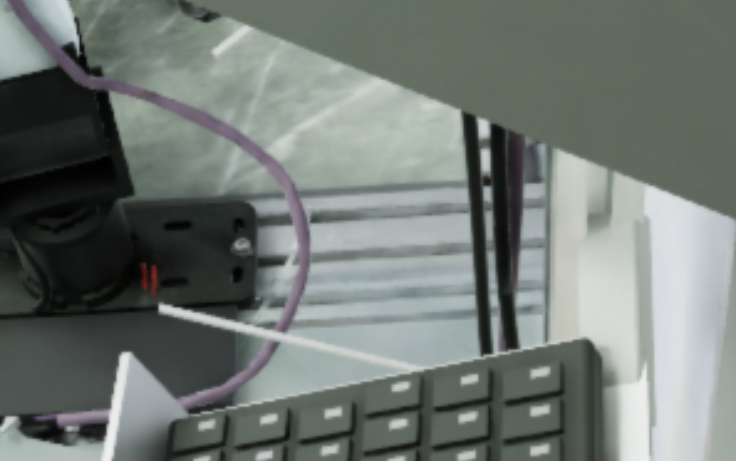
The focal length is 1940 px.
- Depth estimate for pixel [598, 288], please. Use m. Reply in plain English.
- Relative to the camera, pixel [598, 288] sits at a depth of 0.651 meters.
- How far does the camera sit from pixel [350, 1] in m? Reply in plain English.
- Pixel [350, 1] lies at roughly 0.476 meters from the camera.
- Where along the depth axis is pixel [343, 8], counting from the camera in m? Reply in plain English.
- The picture puts pixel [343, 8] at a depth of 0.480 meters.
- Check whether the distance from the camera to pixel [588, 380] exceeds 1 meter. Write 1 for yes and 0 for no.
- 0
